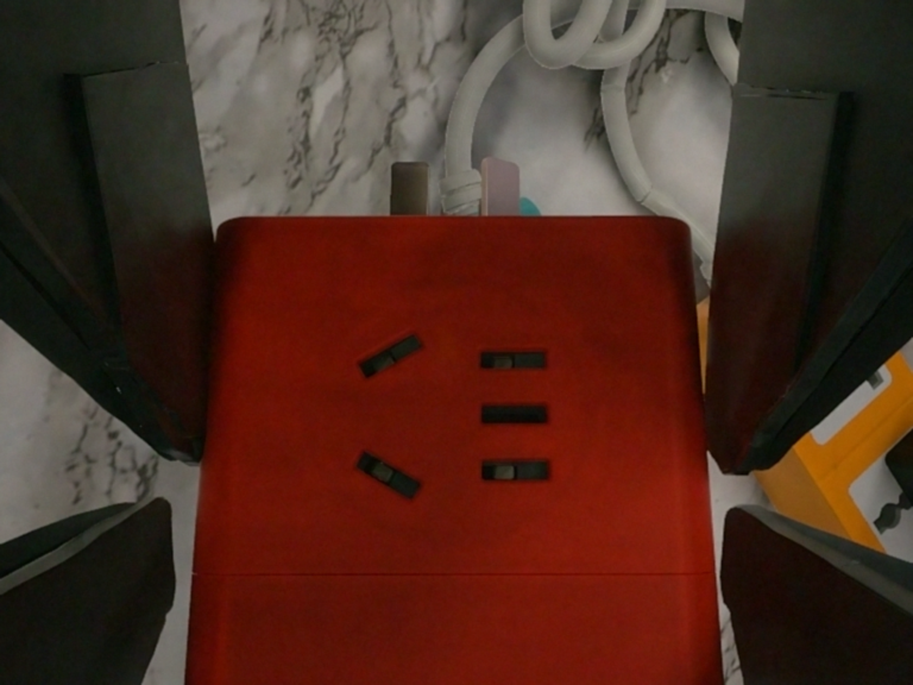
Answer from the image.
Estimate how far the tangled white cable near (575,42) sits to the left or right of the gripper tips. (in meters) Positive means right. +0.033
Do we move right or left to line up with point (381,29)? left
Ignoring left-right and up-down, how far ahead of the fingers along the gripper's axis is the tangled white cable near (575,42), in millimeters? 85
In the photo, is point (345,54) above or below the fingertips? above
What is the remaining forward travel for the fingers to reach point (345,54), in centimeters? 12.3
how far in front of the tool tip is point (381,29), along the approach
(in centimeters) 12.6
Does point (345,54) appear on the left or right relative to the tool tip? left
